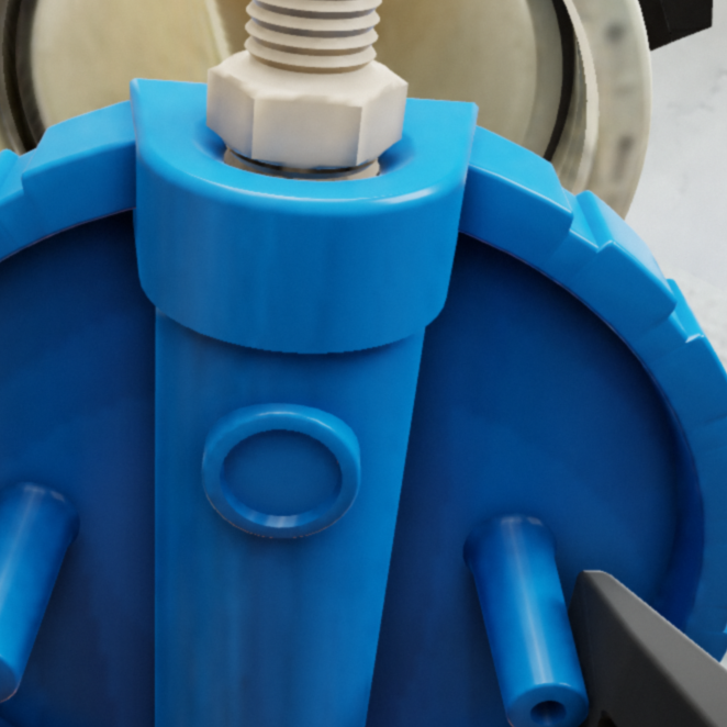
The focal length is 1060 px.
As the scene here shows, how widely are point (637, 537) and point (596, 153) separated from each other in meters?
0.062

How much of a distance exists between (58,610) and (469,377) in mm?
59

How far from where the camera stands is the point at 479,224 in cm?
9.7

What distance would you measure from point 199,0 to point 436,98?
0.075 meters

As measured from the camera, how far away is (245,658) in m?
0.105

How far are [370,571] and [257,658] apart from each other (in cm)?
1.4

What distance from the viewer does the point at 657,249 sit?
0.544 m

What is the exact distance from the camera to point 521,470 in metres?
0.121

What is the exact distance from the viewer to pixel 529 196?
0.096 m

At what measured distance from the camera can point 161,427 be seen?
0.099m

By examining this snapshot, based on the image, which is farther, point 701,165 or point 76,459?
point 701,165

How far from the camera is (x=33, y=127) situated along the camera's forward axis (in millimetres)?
178

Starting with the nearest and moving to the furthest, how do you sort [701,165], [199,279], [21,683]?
[199,279]
[21,683]
[701,165]

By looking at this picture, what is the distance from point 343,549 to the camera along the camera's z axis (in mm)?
100

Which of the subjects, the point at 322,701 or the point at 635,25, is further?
the point at 635,25

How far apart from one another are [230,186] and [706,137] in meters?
0.535

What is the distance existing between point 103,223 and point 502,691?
0.062m

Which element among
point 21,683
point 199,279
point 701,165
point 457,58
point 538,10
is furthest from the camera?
point 701,165

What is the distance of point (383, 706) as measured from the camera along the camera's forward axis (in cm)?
14.1

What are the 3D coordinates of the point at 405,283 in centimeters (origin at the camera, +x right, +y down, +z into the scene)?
(0.3, -0.6, 8.6)

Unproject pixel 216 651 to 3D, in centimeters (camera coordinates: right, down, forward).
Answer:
(-1.5, 2.9, 10.5)

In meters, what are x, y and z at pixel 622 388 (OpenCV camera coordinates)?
(0.028, 0.003, 0.116)

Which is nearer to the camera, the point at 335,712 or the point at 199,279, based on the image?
the point at 199,279
